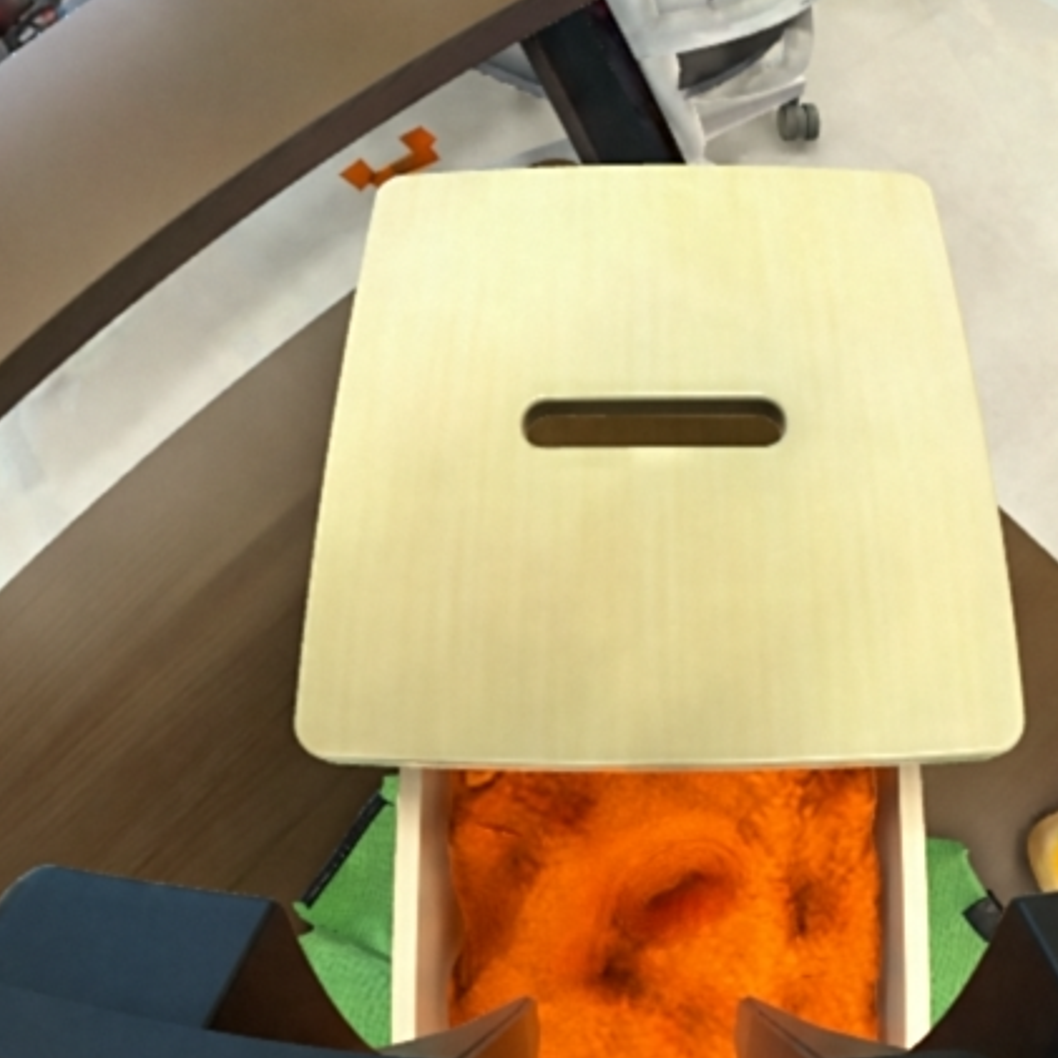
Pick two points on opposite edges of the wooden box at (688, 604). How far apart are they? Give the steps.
Physical size ≈ 14.8 cm
Opposite edges: (307, 601), (1012, 608)
Apparent size = sqrt((1012 - 307)^2 + (608 - 601)^2) = 705 px
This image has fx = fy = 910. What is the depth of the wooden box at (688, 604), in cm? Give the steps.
Depth = focal length * physical size / apparent size = 910 * 14.8 / 705 = 19.1 cm
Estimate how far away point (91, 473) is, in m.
1.116
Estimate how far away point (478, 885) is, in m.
0.202
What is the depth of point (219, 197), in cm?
21.1
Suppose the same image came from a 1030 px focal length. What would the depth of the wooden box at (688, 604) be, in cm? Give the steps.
Depth = focal length * physical size / apparent size = 1030 * 14.8 / 705 = 21.6 cm
